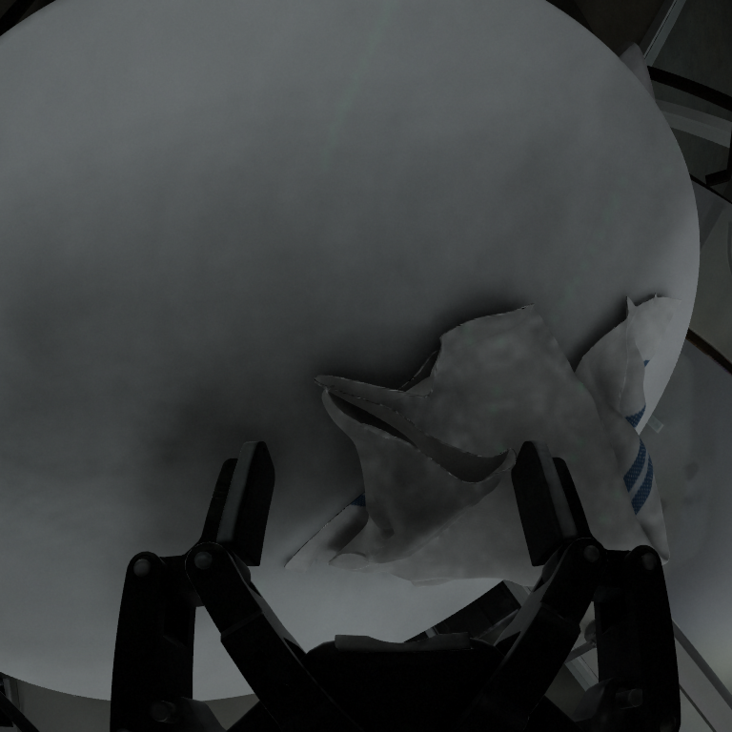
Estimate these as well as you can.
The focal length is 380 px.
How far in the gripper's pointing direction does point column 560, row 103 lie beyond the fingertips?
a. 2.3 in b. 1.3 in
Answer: a.
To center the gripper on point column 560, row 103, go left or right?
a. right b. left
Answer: a.
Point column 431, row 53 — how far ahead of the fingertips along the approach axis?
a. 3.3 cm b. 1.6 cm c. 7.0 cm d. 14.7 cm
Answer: a.
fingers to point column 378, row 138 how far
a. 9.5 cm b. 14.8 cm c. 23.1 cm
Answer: a.
